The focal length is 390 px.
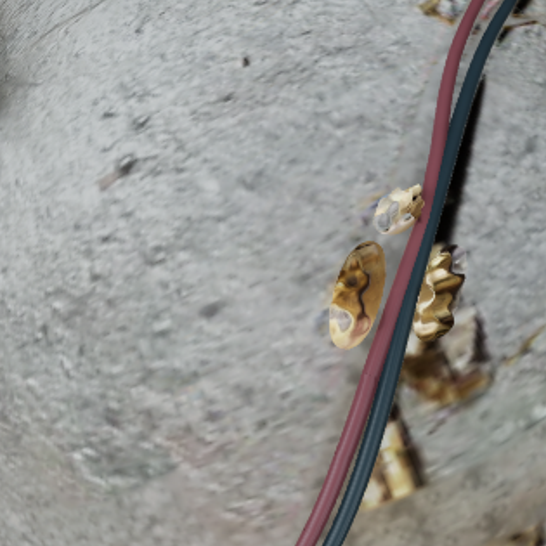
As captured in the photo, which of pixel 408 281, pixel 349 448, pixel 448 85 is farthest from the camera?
pixel 448 85

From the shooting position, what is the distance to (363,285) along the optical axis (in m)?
0.285

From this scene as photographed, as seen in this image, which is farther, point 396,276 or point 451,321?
point 396,276

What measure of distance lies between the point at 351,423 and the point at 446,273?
0.425 ft

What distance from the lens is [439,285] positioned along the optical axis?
0.920 feet

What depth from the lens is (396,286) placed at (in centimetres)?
28.2

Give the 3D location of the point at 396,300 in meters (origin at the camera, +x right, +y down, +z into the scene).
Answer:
(0.090, 0.020, 0.278)

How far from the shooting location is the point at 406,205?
29.1 centimetres

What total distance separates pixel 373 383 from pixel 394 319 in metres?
0.049

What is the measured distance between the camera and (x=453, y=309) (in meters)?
0.271

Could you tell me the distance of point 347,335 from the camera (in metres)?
0.285

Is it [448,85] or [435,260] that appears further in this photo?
[448,85]

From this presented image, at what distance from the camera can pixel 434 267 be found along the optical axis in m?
0.285

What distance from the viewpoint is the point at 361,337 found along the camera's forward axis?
28.1 centimetres

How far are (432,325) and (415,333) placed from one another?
0.060ft

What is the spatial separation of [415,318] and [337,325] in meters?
0.059

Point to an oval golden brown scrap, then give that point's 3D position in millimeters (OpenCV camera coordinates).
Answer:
(363, 290), at (67, 13, 288)

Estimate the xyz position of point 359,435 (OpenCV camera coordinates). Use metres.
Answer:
(0.063, 0.117, 0.262)
